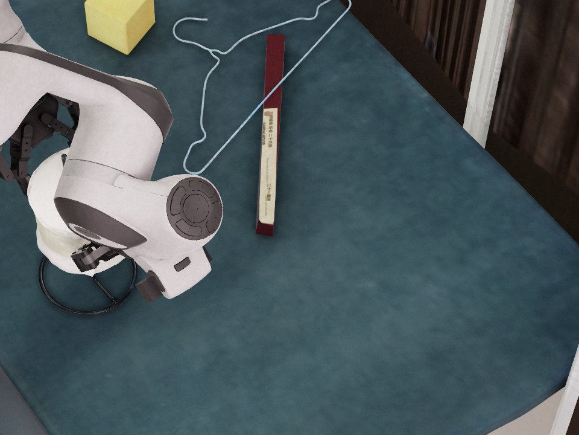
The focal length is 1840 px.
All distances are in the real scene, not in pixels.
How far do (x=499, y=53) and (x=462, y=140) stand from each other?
0.442 ft

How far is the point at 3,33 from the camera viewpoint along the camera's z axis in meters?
2.202

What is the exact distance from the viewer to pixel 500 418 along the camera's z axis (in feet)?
7.690

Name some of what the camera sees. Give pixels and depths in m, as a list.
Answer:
- dark red long box [271,105]: 2.568 m
- light blue clothes hanger [299,18]: 2.663 m

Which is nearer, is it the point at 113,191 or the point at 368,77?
the point at 113,191

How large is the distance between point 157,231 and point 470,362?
568 millimetres

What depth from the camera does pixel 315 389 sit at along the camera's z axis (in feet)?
7.731

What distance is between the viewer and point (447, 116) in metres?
2.604

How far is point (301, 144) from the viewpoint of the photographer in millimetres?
2571

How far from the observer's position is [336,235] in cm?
248.8

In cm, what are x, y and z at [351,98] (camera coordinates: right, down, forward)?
(8.8, -17.0, 261.8)

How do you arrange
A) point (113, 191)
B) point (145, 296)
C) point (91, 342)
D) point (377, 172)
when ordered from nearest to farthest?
point (113, 191) < point (145, 296) < point (91, 342) < point (377, 172)

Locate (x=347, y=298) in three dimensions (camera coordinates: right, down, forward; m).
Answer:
(0.077, 0.107, 2.434)

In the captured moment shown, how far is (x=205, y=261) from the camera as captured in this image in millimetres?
2153

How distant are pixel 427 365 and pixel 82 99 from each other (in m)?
0.647

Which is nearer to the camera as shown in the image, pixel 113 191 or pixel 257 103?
pixel 113 191

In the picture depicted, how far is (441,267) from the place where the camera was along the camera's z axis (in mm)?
2465

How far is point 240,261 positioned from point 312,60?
14.07 inches
